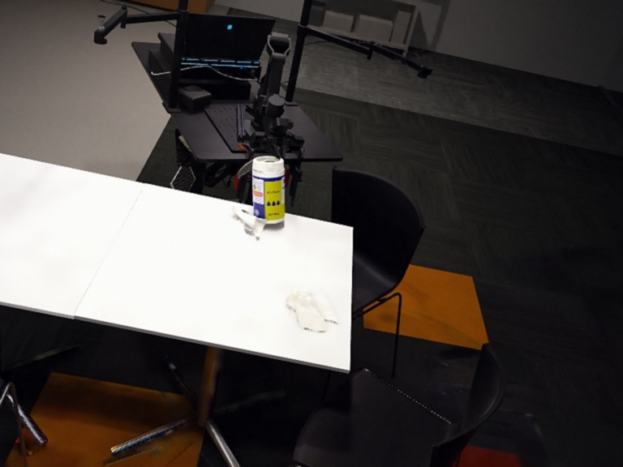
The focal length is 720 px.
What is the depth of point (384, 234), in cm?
283.3
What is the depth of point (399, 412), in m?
2.238
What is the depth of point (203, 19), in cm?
281.3
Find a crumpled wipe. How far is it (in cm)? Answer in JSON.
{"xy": [315, 308], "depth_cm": 212.3}
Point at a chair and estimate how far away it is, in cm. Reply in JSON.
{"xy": [389, 207], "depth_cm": 279.9}
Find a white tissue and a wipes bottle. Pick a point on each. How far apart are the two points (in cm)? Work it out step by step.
White tissue: pixel (249, 217), depth ≈ 244.5 cm
Wipes bottle: pixel (274, 208), depth ≈ 243.7 cm
Difference in the image plane ≈ 9.1 cm
Depth difference = 244.5 - 243.7 = 0.8 cm
Straight-line distance = sqrt(difference in the image plane^2 + depth difference^2) = sqrt(9.1^2 + 0.8^2) = 9.1 cm
